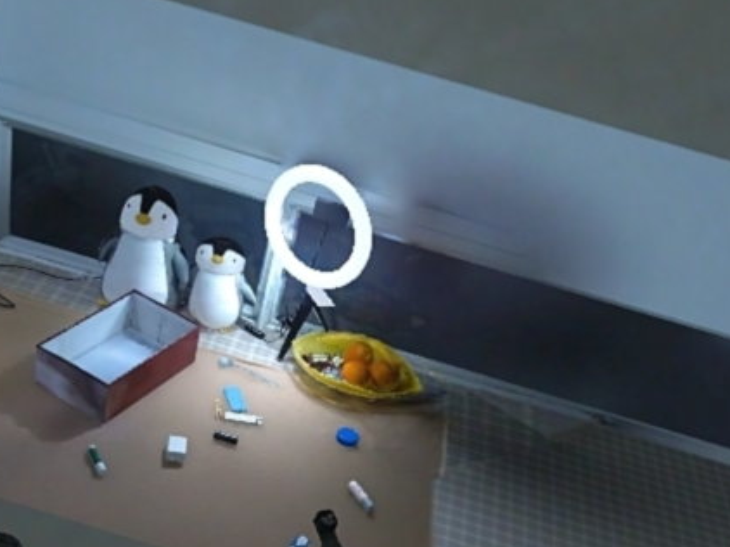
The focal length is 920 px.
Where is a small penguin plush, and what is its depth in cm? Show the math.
Position in the image: (208, 308)
Endpoints: (205, 239), (228, 332)
Span in pixels = sqrt((228 - 205)**2 + (332 - 239)**2) = 96 px
Actual span ~ 23.4 cm
Depth = focal length * actual span / span in pixels = 920 * 23.4 / 96 = 224.2 cm
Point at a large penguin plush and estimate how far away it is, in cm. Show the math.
Position in the image: (153, 253)
Endpoints: (102, 242), (184, 249)
Span in pixels = sqrt((184 - 102)**2 + (249 - 242)**2) = 82 px
Actual span ~ 19.4 cm
Depth = focal length * actual span / span in pixels = 920 * 19.4 / 82 = 217.7 cm
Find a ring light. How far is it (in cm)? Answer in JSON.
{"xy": [301, 272], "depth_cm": 204.2}
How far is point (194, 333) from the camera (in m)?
2.035
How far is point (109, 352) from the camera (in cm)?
206.3
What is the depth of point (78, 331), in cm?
197.4
